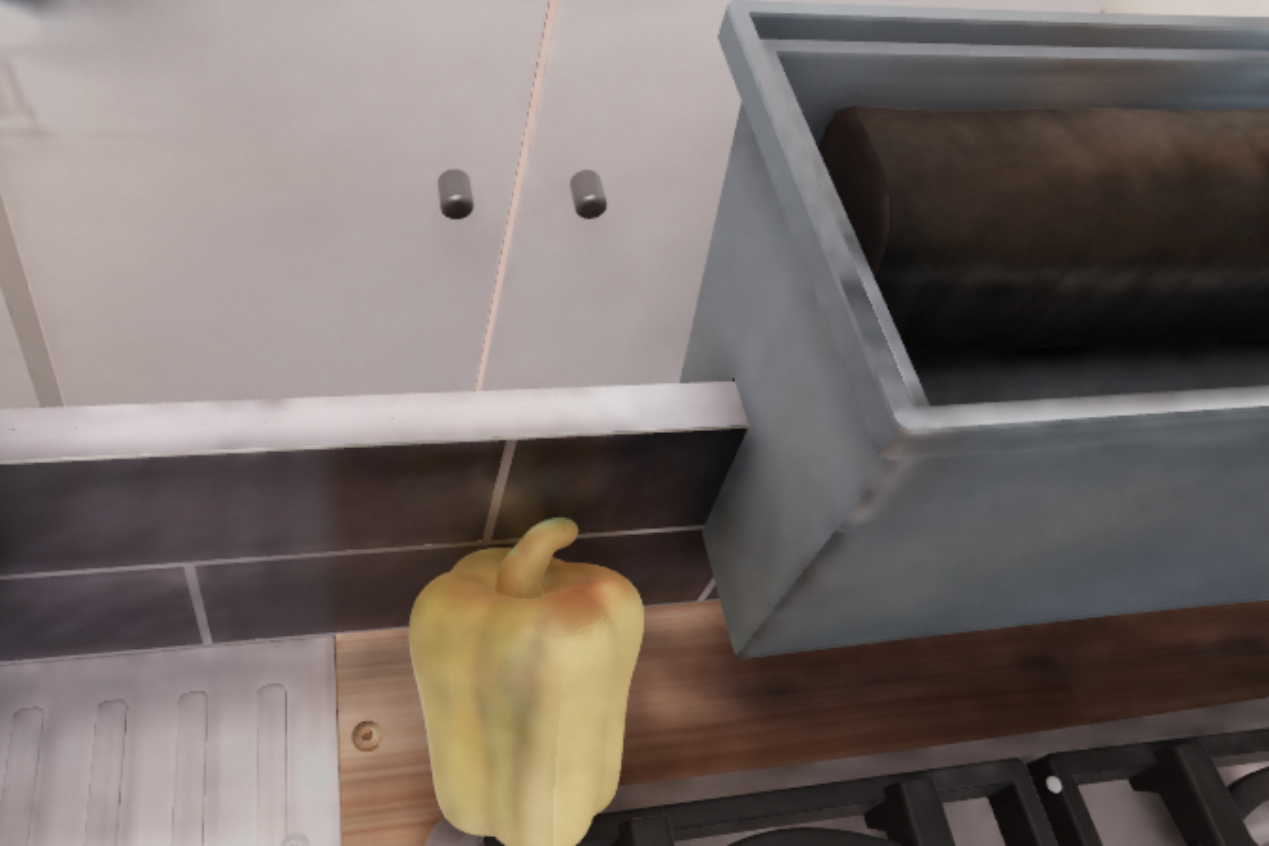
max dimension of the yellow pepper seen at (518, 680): 7 centimetres
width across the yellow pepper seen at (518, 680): 5 centimetres
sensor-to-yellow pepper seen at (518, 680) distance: 20 centimetres
